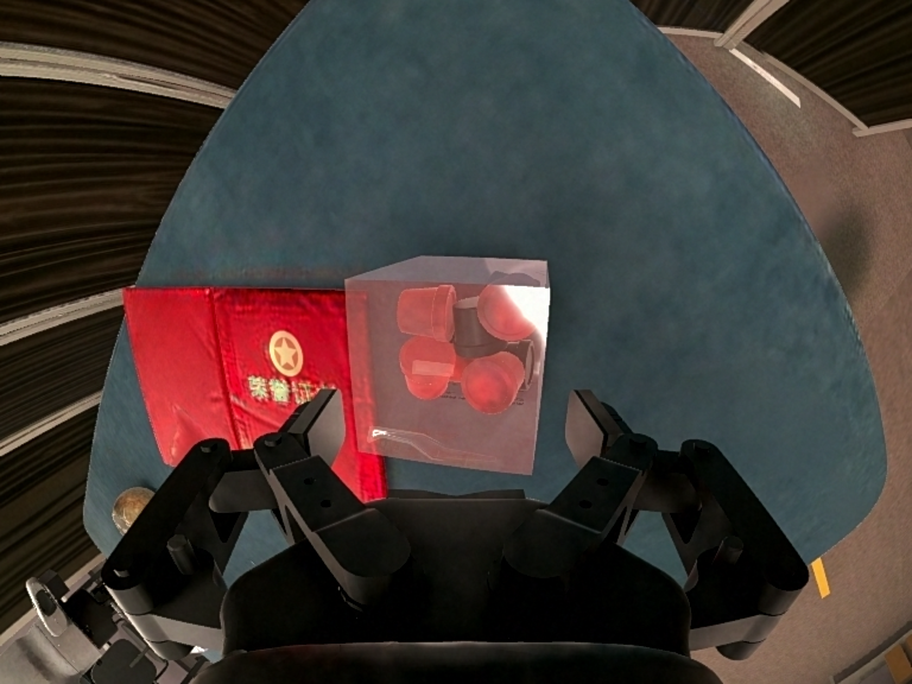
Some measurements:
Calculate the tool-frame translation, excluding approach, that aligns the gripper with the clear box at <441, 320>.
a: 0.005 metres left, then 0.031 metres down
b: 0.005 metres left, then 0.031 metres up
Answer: b
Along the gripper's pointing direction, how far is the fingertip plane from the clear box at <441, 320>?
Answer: 0.013 metres
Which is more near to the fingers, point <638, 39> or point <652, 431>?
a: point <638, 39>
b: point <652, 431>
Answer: b
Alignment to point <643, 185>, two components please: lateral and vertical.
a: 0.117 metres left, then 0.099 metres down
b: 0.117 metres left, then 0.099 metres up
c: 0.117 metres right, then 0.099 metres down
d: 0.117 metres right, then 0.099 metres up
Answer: d
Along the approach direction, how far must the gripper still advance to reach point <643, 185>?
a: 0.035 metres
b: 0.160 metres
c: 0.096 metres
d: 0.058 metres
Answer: c
